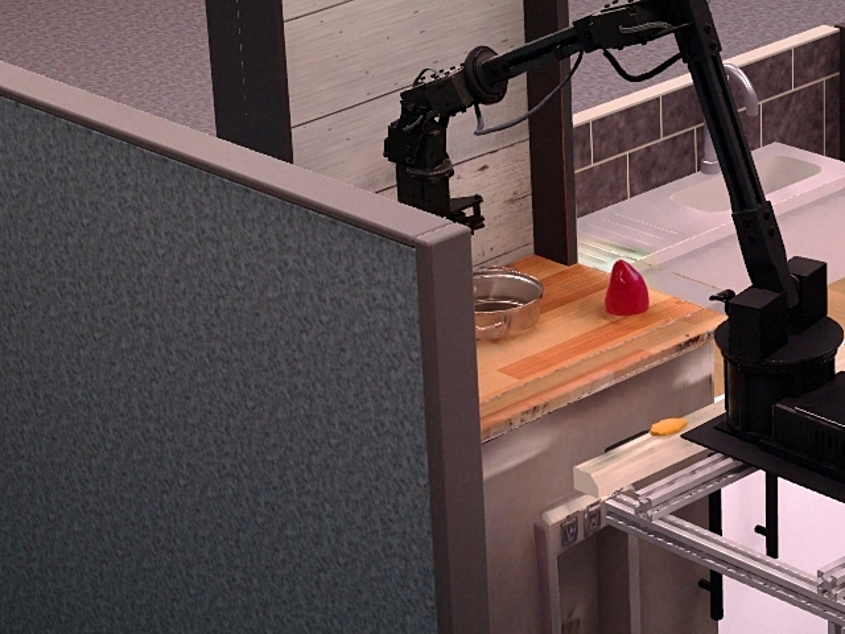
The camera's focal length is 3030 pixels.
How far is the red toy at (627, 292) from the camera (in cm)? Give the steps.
True size: about 4.9 cm
Endpoints: (627, 261), (627, 315)
Size in the image = 315 - 261 = 54 px
Depth = focal length * true size / size in the image = 3030 * 4.9 / 54 = 274.9 cm
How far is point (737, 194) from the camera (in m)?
2.444
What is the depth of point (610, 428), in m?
2.690
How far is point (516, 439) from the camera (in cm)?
261.1
